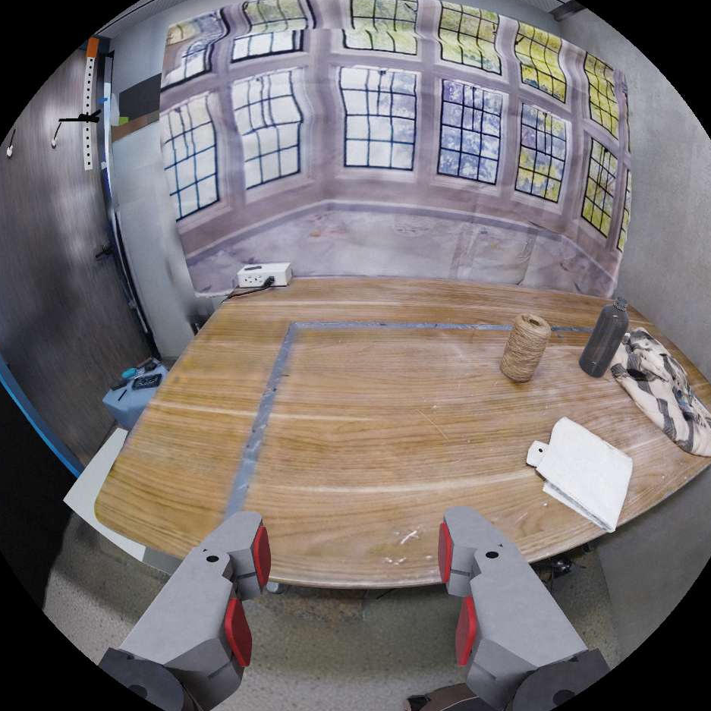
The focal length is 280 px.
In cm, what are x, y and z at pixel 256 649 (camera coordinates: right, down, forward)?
(-35.1, 104.1, 56.5)

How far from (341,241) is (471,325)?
0.414 meters

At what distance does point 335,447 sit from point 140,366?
61.83 inches

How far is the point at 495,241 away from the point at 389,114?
45.6cm

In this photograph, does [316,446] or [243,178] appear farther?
[243,178]

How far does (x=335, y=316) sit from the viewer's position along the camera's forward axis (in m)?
0.602

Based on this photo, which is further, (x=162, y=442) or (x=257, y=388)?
(x=257, y=388)

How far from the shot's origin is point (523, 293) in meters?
0.739

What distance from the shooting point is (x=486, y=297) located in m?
0.697

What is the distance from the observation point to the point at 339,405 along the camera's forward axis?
401 mm

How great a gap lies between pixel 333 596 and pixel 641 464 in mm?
1022

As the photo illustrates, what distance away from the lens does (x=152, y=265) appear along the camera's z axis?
143.3 cm

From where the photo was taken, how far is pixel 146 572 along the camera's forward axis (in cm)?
70.9

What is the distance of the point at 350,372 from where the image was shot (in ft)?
1.501

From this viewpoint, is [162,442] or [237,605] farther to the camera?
[162,442]

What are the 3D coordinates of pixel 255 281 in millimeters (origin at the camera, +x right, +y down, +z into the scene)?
(-273, -199, 720)

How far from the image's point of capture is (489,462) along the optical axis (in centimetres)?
31.7

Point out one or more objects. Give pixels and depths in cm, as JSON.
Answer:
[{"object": "brown twine spool", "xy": [521, 341], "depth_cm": 39.5}, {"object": "beige checked scarf", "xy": [669, 410], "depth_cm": 31.3}, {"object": "white power outlet box", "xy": [279, 270], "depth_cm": 70.5}, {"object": "dark grey bottle", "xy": [591, 363], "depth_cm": 42.5}, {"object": "white folded cloth", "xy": [580, 462], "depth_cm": 28.0}]
